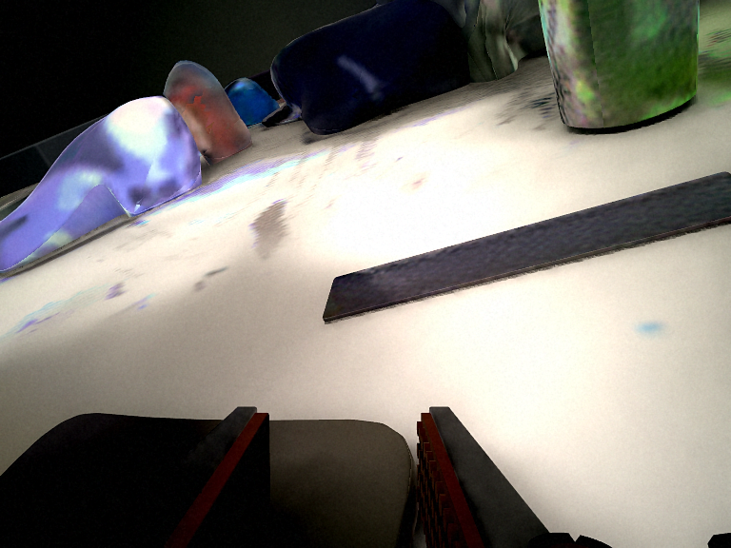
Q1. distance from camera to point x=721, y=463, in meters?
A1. I'd estimate 0.10 meters.

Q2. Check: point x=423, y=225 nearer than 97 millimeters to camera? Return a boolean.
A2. False

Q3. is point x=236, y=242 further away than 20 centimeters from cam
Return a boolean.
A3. True

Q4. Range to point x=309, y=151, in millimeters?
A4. Somewhere near 456 millimeters.

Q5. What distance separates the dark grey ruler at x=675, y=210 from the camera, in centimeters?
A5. Depth: 17 centimeters.

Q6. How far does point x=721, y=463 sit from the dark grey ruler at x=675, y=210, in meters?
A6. Around 0.10 meters.

